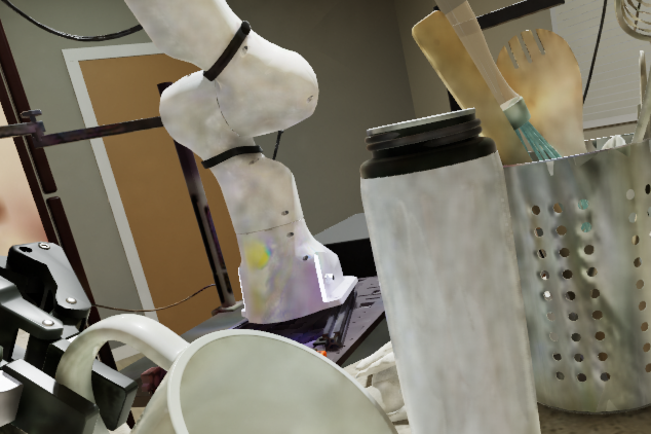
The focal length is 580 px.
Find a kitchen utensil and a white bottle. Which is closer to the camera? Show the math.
Kitchen utensil: pixel (459, 19), depth ~ 37.8 cm
White bottle: pixel (416, 184), depth ~ 25.5 cm
Comparison: 25.5 < 37.8
Closer: white bottle
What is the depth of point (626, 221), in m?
0.369
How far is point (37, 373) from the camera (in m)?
0.206
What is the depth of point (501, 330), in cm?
27.6
